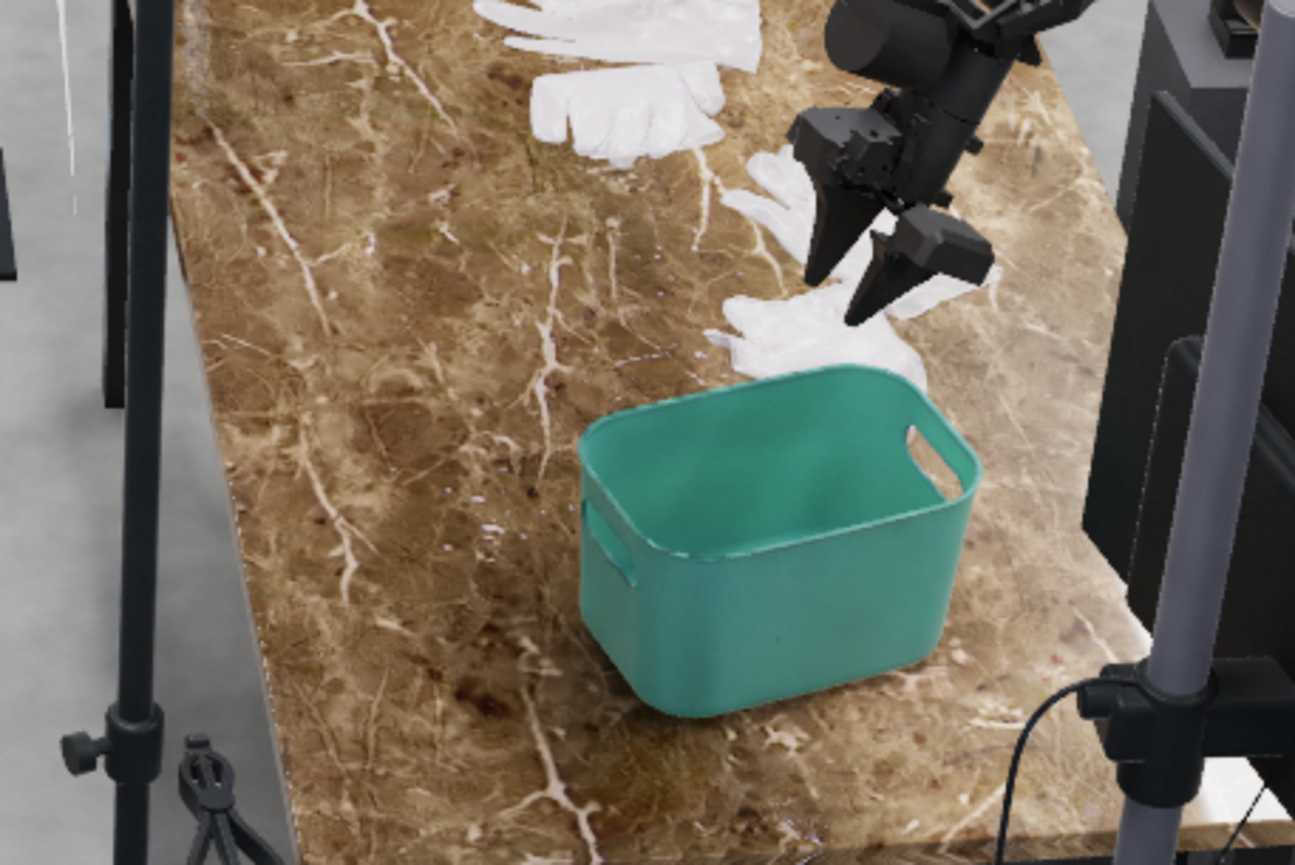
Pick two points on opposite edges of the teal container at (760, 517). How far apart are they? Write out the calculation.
True size ≈ 21.3 cm
Edges: (745, 383), (816, 691)
Size in pixels = √((816 − 745)² + (691 − 383)²) = 316 px
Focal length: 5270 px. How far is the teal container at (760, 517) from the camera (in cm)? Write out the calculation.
Depth = focal length × true size ÷ size in pixels = 5270 × 21.3 ÷ 316 = 355.2 cm
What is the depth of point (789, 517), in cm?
357.0
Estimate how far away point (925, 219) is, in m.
3.383
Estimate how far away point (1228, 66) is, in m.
4.156
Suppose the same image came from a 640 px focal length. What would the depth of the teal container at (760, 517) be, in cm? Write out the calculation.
Depth = focal length × true size ÷ size in pixels = 640 × 21.3 ÷ 316 = 43.1 cm
